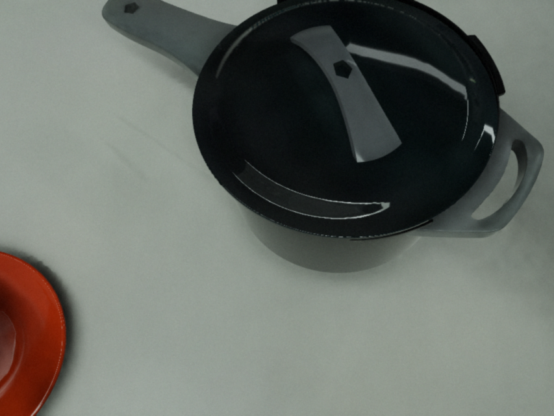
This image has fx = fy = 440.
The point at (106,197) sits 24.0 cm from the camera.
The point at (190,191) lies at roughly 24.5 cm from the camera.
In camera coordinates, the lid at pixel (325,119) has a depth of 15.5 cm.
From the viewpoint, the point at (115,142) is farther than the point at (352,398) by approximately 3.9 cm.
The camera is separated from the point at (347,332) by 22.4 cm.
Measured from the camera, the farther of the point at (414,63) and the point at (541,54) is the point at (541,54).
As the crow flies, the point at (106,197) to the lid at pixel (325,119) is 14.3 cm.
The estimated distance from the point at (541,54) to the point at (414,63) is 19.3 cm.
